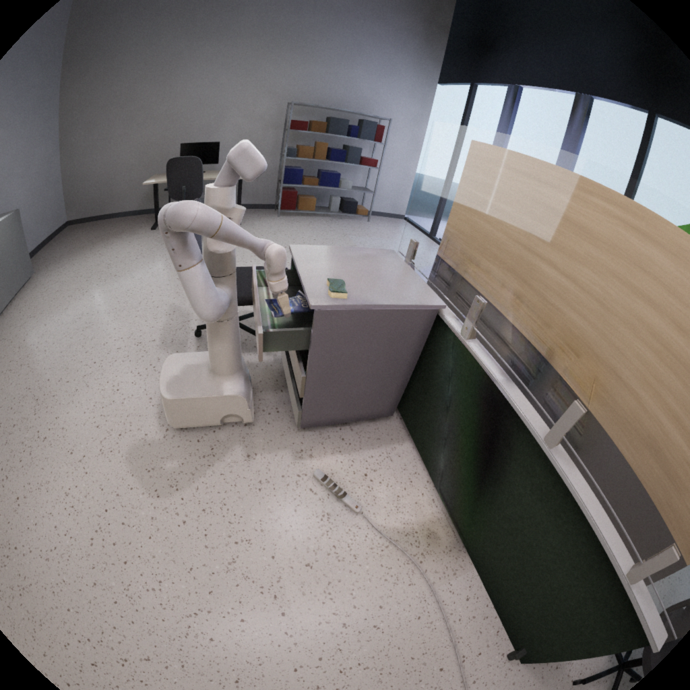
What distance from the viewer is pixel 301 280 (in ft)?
4.242

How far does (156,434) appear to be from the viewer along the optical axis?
1.461 meters

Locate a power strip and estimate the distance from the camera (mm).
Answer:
(352, 504), 1373 mm

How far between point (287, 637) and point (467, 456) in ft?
3.765

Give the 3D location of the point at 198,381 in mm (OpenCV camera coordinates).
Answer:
(-762, 187, 1474)

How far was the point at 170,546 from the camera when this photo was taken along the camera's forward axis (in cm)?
103.2

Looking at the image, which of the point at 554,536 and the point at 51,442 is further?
the point at 51,442

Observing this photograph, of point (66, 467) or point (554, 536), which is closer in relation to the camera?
point (554, 536)

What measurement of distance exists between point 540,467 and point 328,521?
977 mm

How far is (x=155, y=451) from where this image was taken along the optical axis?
4.547 feet

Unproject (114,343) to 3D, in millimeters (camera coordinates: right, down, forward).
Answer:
(-1755, -8, 1898)

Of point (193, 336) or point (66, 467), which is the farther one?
point (193, 336)

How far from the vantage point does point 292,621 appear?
90.4 cm

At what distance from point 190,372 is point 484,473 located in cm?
153.4

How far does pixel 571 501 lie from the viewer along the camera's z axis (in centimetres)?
75.4

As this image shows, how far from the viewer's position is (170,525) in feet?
3.645

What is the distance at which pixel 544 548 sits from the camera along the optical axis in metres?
0.819

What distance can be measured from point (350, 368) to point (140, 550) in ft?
4.435
